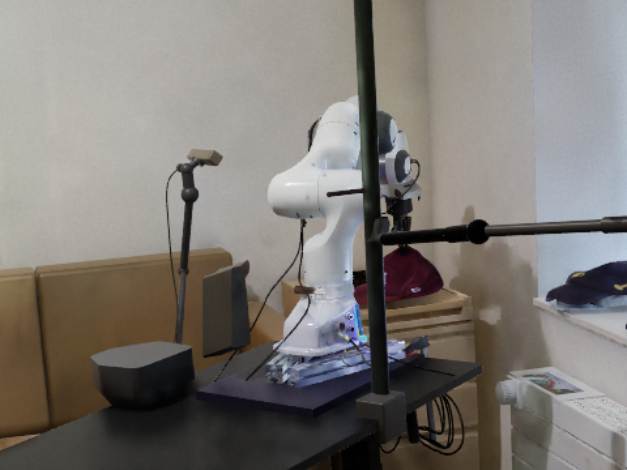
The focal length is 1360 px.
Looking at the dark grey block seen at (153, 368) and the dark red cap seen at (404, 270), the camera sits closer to the dark grey block.
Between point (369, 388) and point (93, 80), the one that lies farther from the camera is point (93, 80).
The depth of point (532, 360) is 369 centimetres.
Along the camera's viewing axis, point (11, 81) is 393 centimetres out.
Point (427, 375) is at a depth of 303 centimetres.
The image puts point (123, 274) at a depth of 395 centimetres.
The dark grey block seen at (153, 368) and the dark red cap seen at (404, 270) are 113 centimetres apart.
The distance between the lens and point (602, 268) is 344 centimetres.
